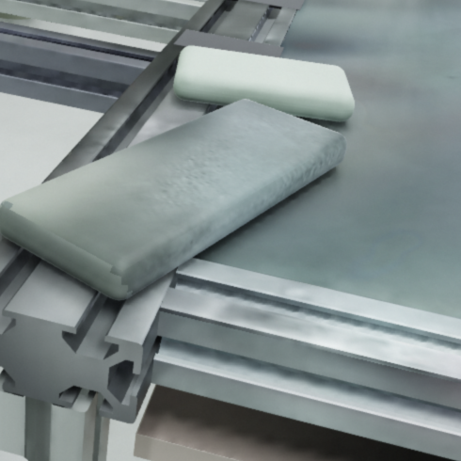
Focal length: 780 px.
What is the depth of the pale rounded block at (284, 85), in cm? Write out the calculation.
Physical span ≈ 8.1 cm
Edge pixels: (176, 71), (352, 95)
Span in the image = √((352 - 176)² + (95 - 71)²) = 178 px
Distance = focal length × physical span / span in the image = 780 × 8.1 / 178 = 35.5 cm
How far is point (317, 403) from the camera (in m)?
0.227
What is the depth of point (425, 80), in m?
0.431
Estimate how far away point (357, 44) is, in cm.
47.4
